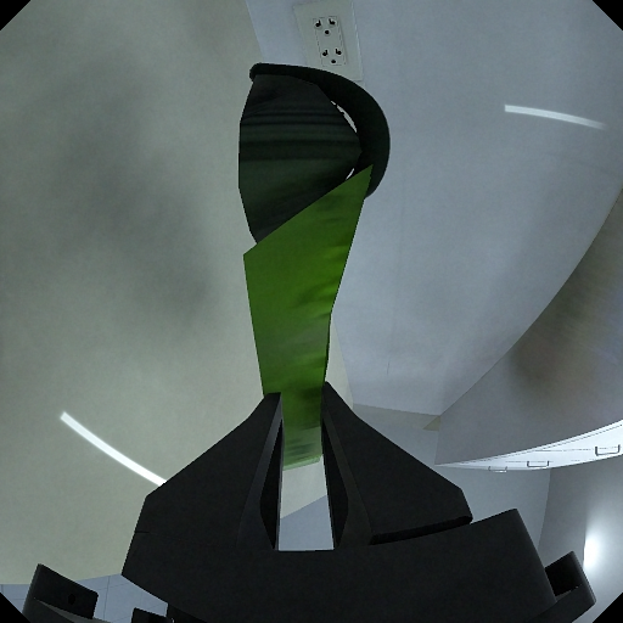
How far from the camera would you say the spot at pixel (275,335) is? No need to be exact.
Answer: The camera sees the spot at pixel (275,335) at a depth of 3in.
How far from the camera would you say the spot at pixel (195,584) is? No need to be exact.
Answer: The camera sees the spot at pixel (195,584) at a depth of 1in.
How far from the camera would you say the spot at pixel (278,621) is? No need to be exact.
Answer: The camera sees the spot at pixel (278,621) at a depth of 1in.
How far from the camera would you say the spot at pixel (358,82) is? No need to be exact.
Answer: The camera sees the spot at pixel (358,82) at a depth of 12in.
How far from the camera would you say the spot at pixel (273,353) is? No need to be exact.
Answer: The camera sees the spot at pixel (273,353) at a depth of 4in.
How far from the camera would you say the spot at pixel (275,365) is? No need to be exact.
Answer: The camera sees the spot at pixel (275,365) at a depth of 4in.
